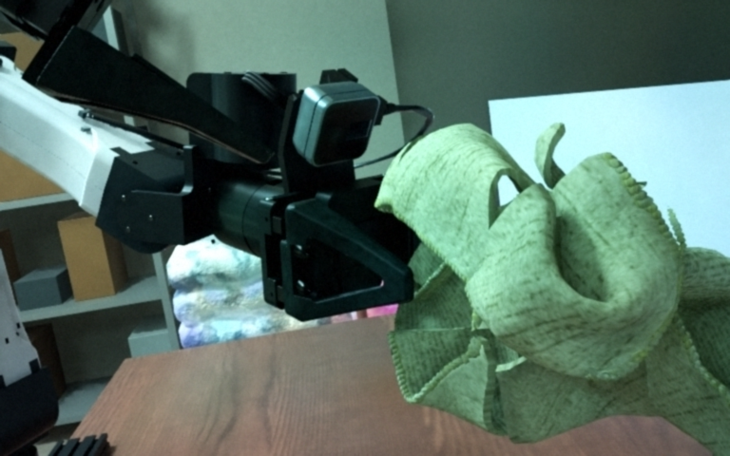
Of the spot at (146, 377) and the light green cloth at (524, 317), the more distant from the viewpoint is the spot at (146, 377).
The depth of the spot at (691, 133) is 792 millimetres.
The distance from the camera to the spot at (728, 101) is 715 millimetres.
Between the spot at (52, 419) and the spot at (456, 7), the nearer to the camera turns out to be the spot at (52, 419).
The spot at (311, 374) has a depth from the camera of 1004 millimetres.
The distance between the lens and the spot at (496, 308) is 259 millimetres.
